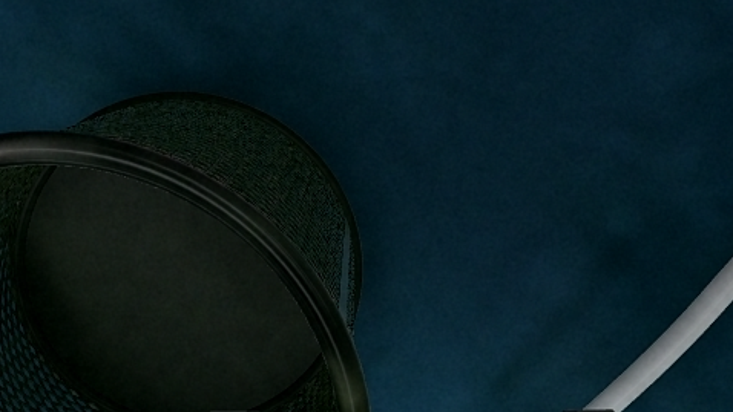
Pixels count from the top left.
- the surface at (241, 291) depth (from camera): 24.9 cm
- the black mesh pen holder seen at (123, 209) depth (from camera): 24.6 cm
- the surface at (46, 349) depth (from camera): 25.1 cm
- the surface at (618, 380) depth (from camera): 22.1 cm
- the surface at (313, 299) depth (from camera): 14.8 cm
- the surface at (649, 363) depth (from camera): 21.8 cm
